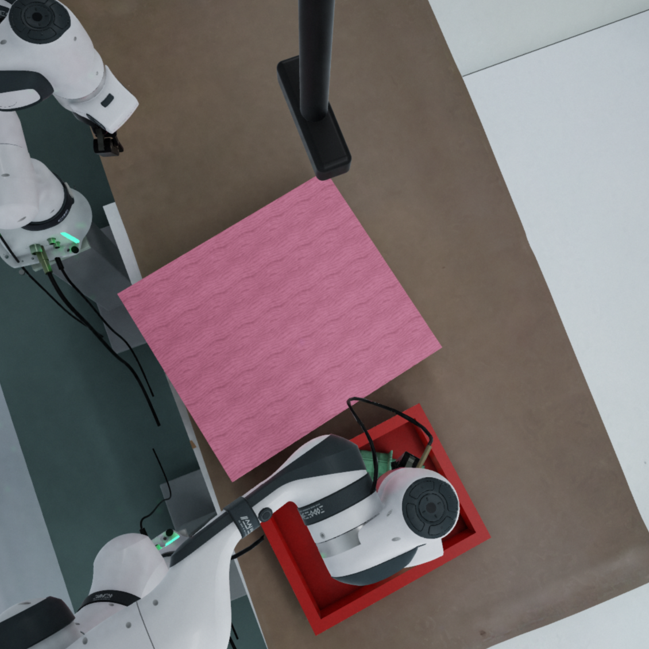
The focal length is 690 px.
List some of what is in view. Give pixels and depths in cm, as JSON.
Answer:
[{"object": "pink platform", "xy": [247, 323], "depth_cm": 134.3}]

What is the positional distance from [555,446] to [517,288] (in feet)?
1.124

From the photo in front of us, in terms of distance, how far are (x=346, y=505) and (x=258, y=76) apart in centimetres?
106.9

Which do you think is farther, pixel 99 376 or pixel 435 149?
pixel 99 376

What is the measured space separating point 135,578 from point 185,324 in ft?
1.586

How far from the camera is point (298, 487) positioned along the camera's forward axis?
31.79 inches

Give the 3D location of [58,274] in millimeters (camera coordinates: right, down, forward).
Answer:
(-653, -122, 1699)

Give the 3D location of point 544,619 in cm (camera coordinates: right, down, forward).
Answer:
(44.0, 59.2, 135.5)

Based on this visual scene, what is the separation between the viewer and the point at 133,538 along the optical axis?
43.65 inches

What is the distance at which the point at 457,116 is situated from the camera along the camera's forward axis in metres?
1.521

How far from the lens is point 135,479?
2105mm

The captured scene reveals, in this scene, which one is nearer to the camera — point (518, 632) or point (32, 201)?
point (32, 201)

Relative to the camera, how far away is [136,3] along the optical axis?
5.085 feet

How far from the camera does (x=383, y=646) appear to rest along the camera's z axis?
1.339 m

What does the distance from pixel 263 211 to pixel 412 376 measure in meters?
0.457

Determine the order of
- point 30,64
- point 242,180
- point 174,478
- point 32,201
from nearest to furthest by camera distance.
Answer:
1. point 30,64
2. point 32,201
3. point 242,180
4. point 174,478

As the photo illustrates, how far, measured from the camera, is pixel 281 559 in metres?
1.294

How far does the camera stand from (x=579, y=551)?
1378 millimetres
